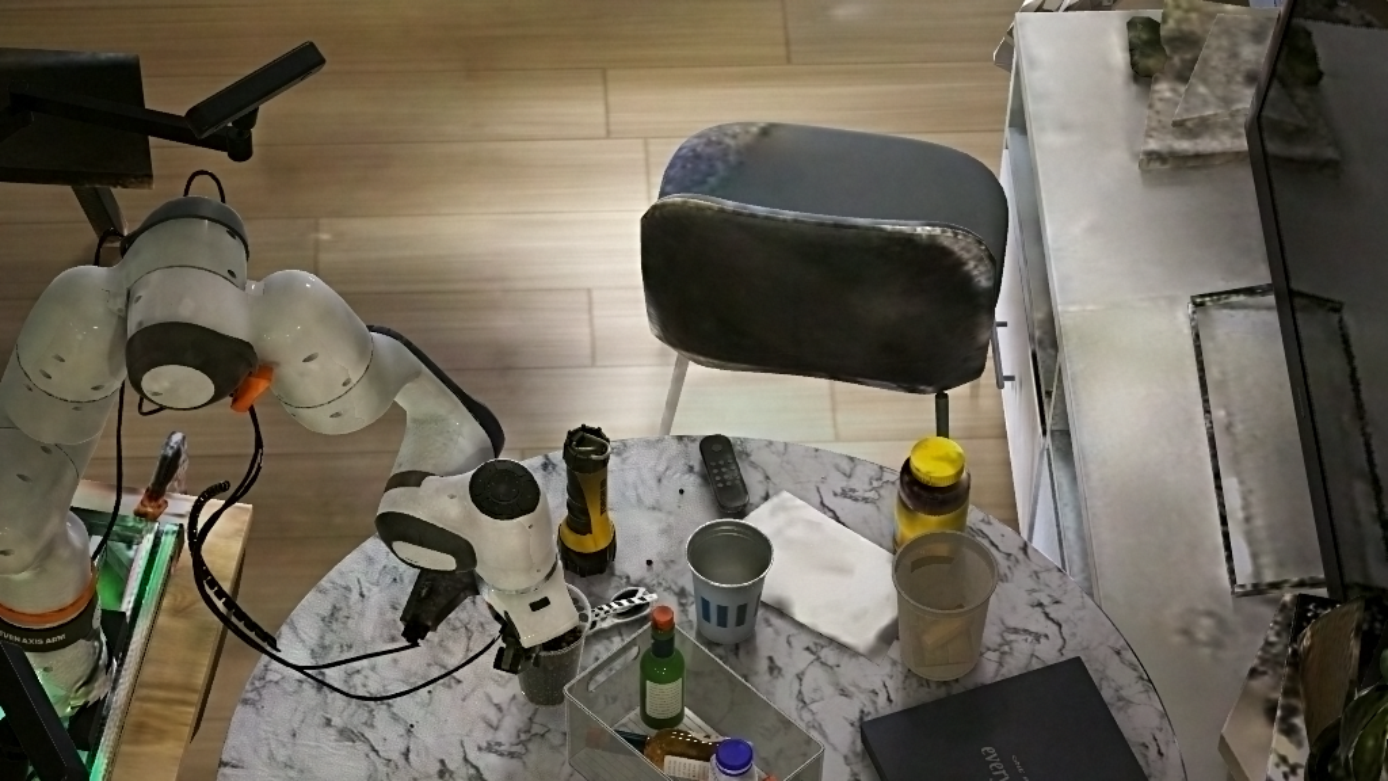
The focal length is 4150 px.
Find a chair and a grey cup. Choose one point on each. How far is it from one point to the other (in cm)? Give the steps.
Chair: pixel (847, 255), depth ≈ 500.9 cm
Grey cup: pixel (727, 616), depth ≈ 456.9 cm
Offset in the image plane ≈ 43.7 cm
Depth offset = 500.9 - 456.9 = 44.0 cm
Total distance = √(offset in the image plane² + depth offset²) = √(43.7² + 44.0²) = 62.0 cm
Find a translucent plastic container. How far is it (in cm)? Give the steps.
Location: (946, 639)
Edges: (945, 530), (945, 680)
Apparent size = 680 - 530 = 150 px
Actual size ≈ 16.9 cm
Depth = focal length · actual size / apparent size = 4150 · 16.9 / 150 = 467.6 cm
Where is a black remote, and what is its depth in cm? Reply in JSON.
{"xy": [733, 501], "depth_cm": 473.5}
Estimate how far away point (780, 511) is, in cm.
473.5
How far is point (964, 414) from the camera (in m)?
5.823
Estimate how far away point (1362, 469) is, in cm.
470.0
